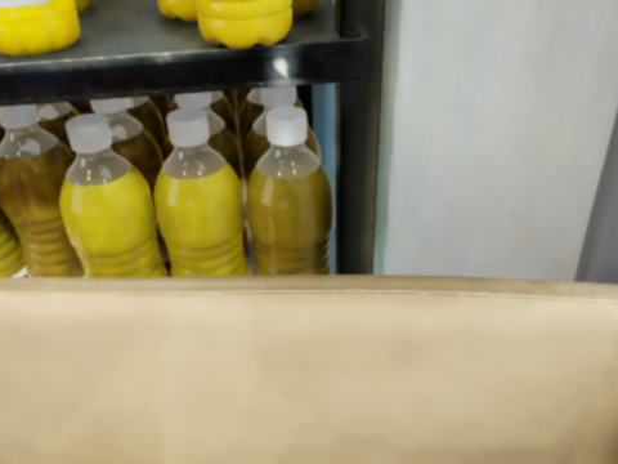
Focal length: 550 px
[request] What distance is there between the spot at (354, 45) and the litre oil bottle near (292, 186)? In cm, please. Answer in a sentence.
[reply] The actual distance between the spot at (354, 45) and the litre oil bottle near (292, 186) is close to 12.4 cm.
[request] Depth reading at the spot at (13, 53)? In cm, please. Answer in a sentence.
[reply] The estimated depth of the spot at (13, 53) from the camera is 36.0 cm.
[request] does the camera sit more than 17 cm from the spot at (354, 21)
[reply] yes
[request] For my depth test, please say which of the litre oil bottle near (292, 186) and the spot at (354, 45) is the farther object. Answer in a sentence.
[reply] Comparing how far the litre oil bottle near (292, 186) and the spot at (354, 45) are from the camera, the farther is the litre oil bottle near (292, 186).
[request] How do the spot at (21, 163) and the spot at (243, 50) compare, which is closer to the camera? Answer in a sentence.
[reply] Out of the spot at (21, 163) and the spot at (243, 50), closest to the camera is the spot at (243, 50).
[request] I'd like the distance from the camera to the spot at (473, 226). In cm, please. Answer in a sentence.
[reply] In this image, the depth of the spot at (473, 226) is roughly 28.7 cm.
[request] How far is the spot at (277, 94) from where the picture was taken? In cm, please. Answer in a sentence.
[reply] The image puts the spot at (277, 94) at a depth of 50.5 cm.
